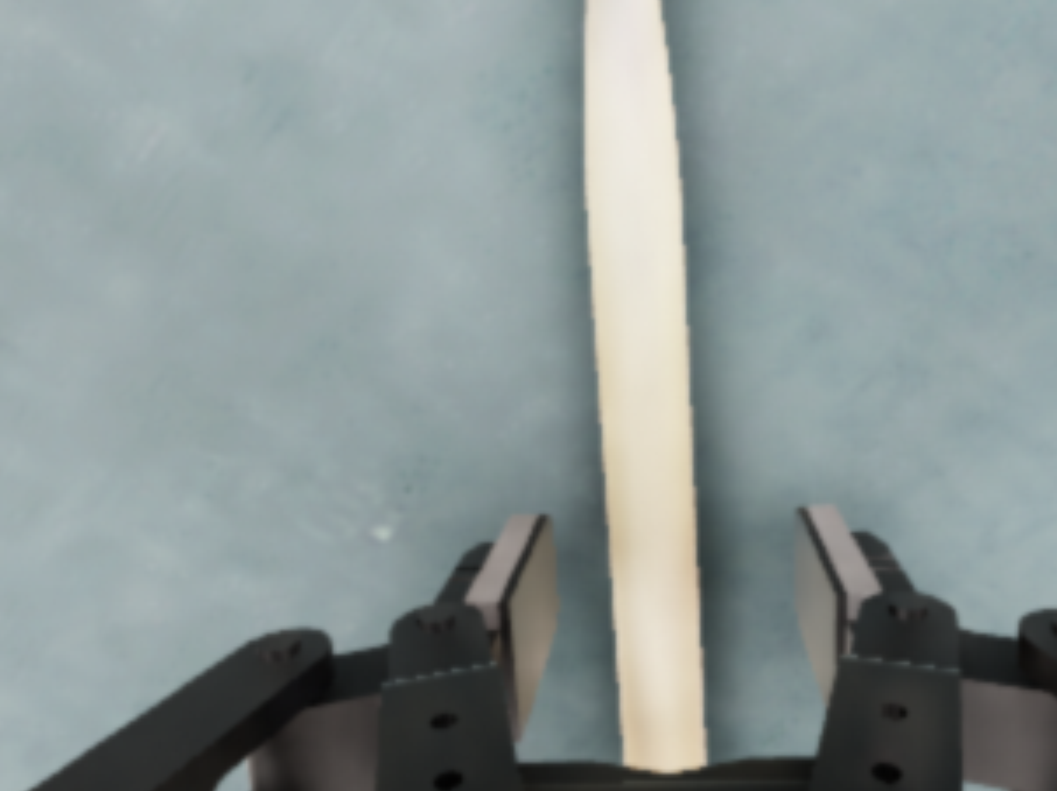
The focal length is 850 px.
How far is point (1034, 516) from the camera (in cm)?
16.5
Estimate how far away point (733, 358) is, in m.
0.160
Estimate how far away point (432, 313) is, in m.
0.160
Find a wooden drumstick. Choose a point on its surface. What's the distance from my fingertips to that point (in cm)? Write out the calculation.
Where the fingertips would meet: pixel (674, 573), depth ≈ 15.1 cm
Wooden drumstick: pixel (652, 442), depth ≈ 14.7 cm
Forward = object depth - fingertip depth = 14.7 - 15.1 = -0.4 cm
Right of the fingertips ≈ -0.4 cm
Down from the fingertips ≈ -2.3 cm
Distance = √(forward² + right² + down²) = √((-0.4)² + (-0.4)² + (-2.3)²) = 2.4 cm
